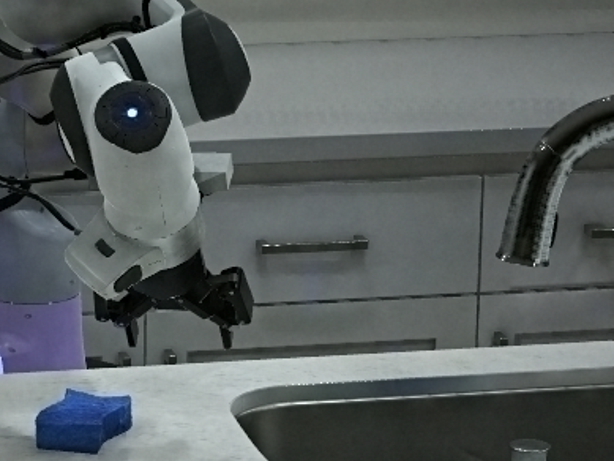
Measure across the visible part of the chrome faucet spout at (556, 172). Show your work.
Real size: about 16.2 cm
Edges: (510, 263), (595, 99)
Size in pixels = sqrt((595 - 510)^2 + (263 - 99)^2) = 185 px
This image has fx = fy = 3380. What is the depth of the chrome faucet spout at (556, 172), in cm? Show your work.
Depth = focal length * real size / size in pixels = 3380 * 16.2 / 185 = 296.0 cm
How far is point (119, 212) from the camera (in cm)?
304.7
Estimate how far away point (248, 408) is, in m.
3.440
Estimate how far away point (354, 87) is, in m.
4.906
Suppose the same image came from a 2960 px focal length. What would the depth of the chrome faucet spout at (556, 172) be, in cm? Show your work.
Depth = focal length * real size / size in pixels = 2960 * 16.2 / 185 = 259.2 cm
